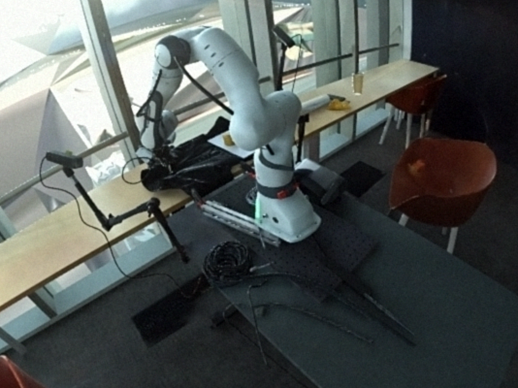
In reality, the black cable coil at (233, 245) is 0.154 m wide.
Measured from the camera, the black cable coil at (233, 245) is 0.934 m away.
